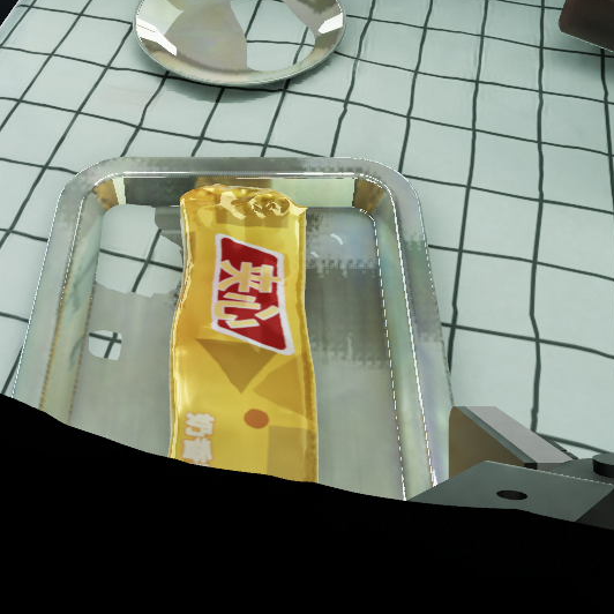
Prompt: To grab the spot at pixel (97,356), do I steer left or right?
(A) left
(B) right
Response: A

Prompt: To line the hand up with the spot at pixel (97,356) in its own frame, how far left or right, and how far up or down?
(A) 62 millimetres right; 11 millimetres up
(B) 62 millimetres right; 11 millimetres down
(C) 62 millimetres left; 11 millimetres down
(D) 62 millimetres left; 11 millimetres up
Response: C

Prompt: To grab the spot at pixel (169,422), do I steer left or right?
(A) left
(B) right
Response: A

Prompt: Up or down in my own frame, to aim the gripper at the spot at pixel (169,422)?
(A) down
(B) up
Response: A

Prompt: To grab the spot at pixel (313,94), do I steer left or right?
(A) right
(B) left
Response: A

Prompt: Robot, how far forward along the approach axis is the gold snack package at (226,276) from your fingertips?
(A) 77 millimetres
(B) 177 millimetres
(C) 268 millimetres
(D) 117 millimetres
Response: B

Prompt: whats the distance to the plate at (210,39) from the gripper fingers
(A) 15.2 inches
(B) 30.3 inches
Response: A

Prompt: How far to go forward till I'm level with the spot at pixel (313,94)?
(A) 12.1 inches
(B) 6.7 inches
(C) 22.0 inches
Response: A

